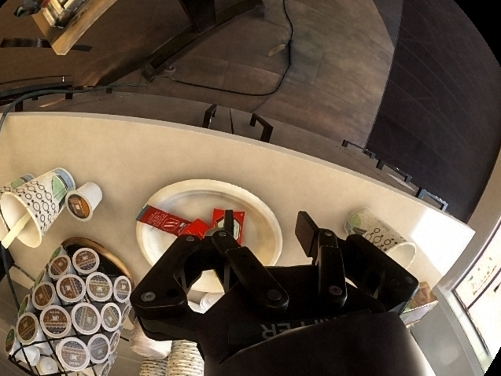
What move in the gripper's own frame would carry the fingertips to point column 53, row 112 in centimetres? Roughly is fine. Spell it out.
thirty-two centimetres to the left, thirteen centimetres up, twelve centimetres forward
what sideways move puts the gripper in line with point column 28, row 187 in centimetres? Roughly is fine. Spell it out.
twenty-nine centimetres to the left
does point column 101, row 315 fall within 20 centimetres of gripper tips
no
To aim at point column 28, row 187, must I shift up or down in what my camera sees?
up
